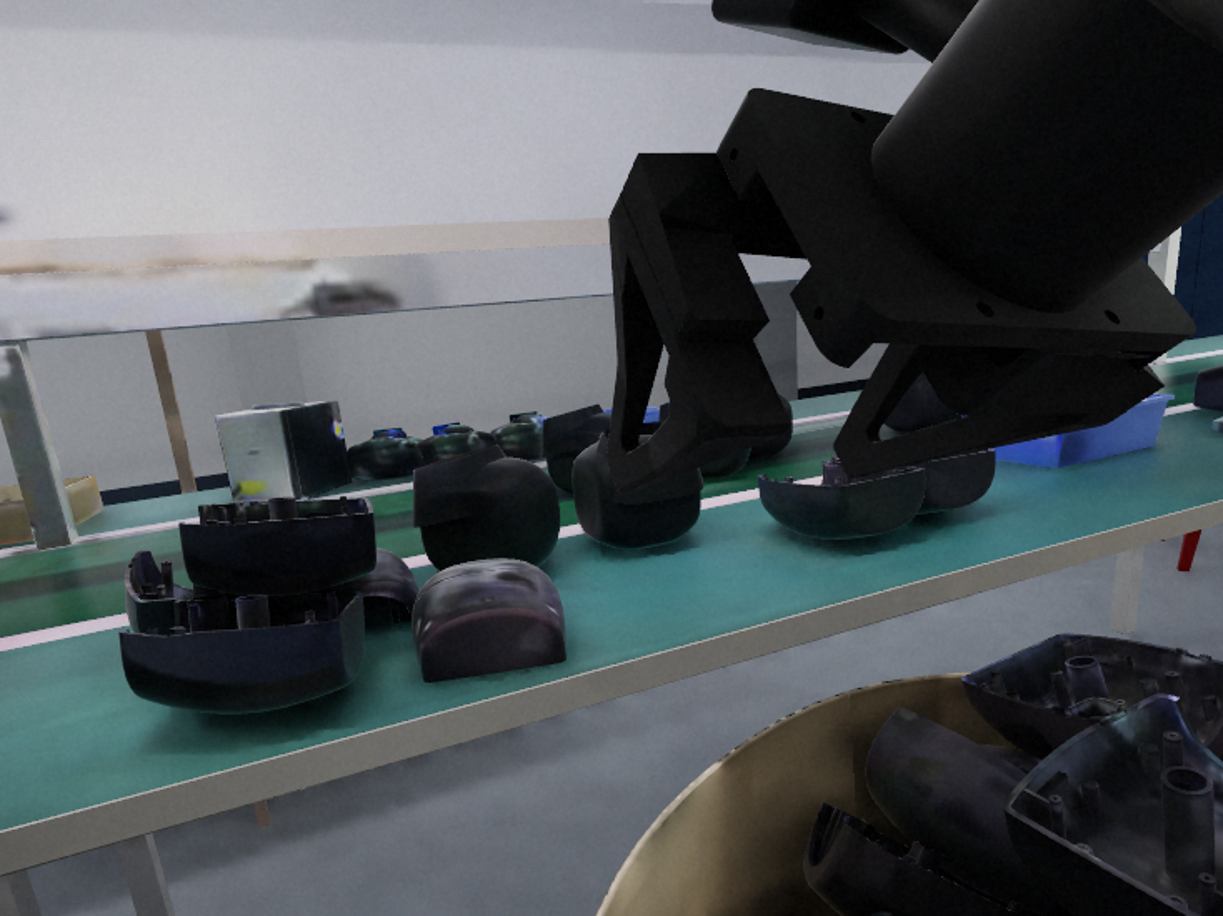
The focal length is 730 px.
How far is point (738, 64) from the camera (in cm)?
119.7
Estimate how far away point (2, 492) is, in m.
1.163
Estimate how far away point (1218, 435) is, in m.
0.922
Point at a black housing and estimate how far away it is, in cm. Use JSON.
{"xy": [1215, 896], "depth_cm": 29.4}
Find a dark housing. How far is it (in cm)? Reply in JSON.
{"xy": [500, 620], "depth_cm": 45.9}
